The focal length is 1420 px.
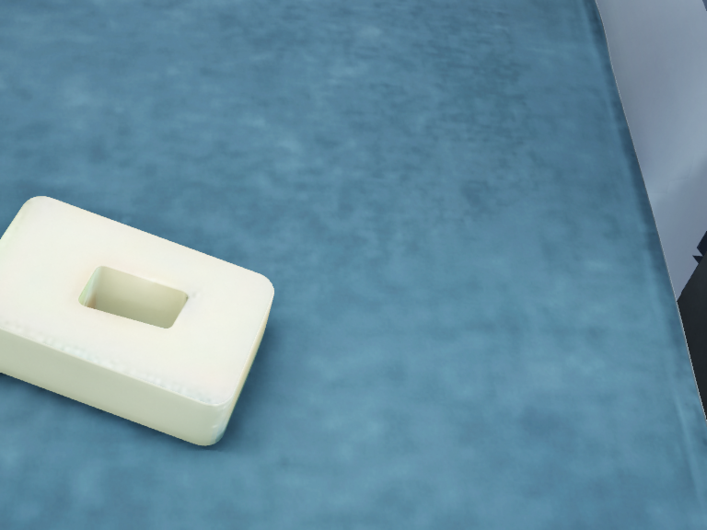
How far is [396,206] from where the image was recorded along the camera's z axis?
2.211ft

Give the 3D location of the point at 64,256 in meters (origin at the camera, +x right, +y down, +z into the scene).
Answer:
(-0.117, -0.004, 0.575)

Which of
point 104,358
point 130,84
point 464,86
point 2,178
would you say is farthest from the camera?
point 464,86

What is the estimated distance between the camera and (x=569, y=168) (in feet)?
2.349

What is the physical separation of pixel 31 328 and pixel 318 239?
0.153 meters

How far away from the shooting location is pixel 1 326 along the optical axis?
1.795 feet

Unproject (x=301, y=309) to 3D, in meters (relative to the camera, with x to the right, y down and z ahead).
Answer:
(-0.023, 0.020, 0.622)

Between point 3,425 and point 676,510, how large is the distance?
27.8cm

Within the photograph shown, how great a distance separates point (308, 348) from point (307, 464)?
5.9cm

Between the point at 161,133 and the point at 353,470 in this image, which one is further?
the point at 161,133

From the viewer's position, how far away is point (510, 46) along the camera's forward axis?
77.0cm

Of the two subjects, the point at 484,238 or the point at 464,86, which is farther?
the point at 464,86

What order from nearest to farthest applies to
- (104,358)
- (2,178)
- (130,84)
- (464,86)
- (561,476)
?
(104,358) → (561,476) → (2,178) → (130,84) → (464,86)

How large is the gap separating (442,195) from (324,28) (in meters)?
0.125

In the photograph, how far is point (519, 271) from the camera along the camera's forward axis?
2.175ft

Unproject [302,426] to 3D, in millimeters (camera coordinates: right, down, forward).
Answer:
(-21, 66, 582)

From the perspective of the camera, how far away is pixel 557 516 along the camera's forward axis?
1.899 ft

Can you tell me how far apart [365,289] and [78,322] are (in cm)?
14.0

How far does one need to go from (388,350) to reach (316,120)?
0.465ft

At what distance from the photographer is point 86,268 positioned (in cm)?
57.3

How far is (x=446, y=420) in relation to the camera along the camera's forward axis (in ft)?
1.964

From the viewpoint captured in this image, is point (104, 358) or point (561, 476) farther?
point (561, 476)

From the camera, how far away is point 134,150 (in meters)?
0.663
